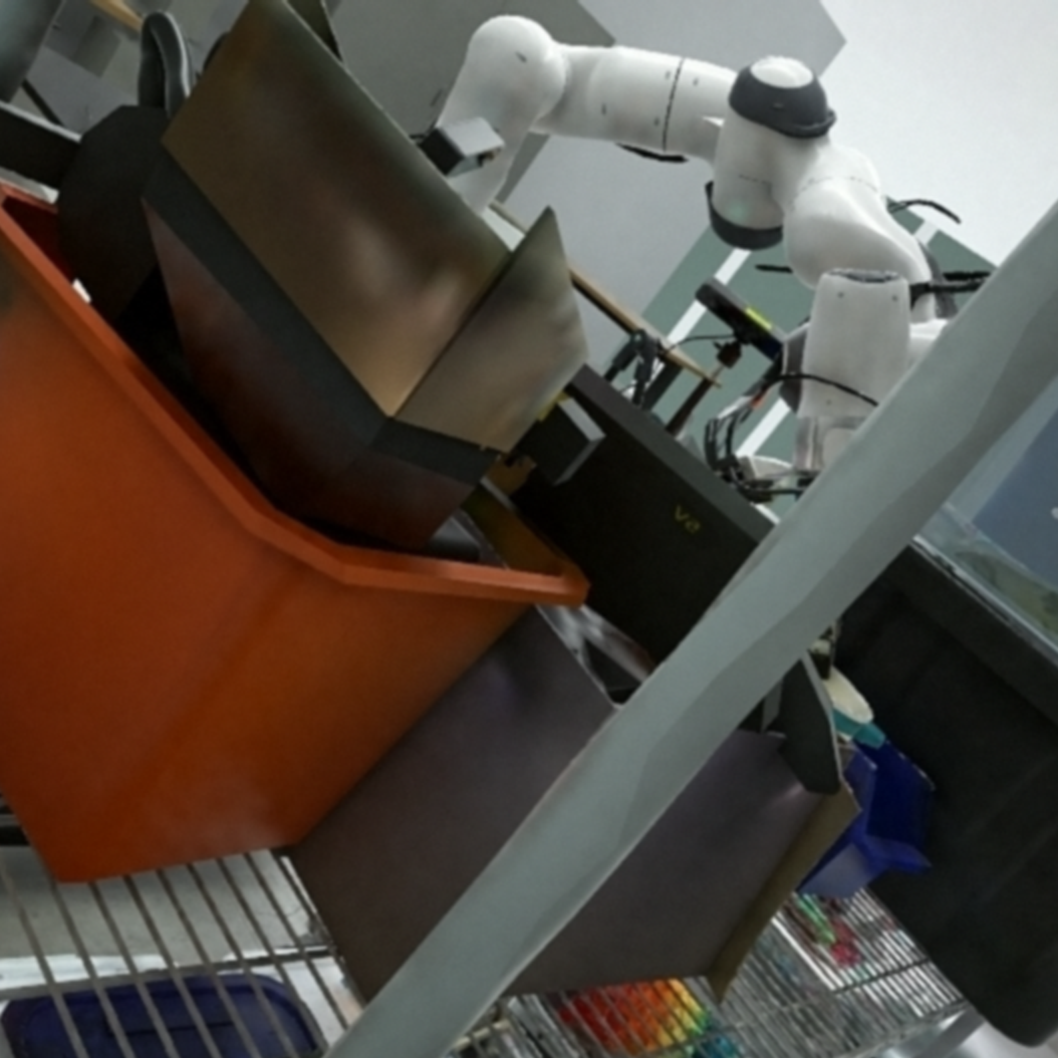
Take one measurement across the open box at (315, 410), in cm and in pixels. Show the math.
True span ≈ 14.8 cm
Endpoints: (161, 271), (442, 524)
Span in pixels = √((442 - 161)² + (524 - 271)²) = 378 px
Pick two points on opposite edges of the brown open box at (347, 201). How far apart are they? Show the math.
True span ≈ 16.6 cm
Endpoints: (203, 71), (558, 392)
Span in pixels = √((558 - 203)² + (392 - 71)²) = 479 px
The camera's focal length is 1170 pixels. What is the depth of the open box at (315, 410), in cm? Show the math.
Depth = focal length · true span / span in pixels = 1170 · 14.8 / 378 = 45.8 cm
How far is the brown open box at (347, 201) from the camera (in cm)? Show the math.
Depth = focal length · true span / span in pixels = 1170 · 16.6 / 479 = 40.5 cm
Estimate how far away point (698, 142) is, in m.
1.406
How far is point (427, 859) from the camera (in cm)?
58.3
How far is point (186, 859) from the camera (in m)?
0.565
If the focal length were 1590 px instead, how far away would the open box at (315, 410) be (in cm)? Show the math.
Depth = focal length · true span / span in pixels = 1590 · 14.8 / 378 = 62.3 cm
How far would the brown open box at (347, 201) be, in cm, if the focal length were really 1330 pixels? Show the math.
Depth = focal length · true span / span in pixels = 1330 · 16.6 / 479 = 46.1 cm
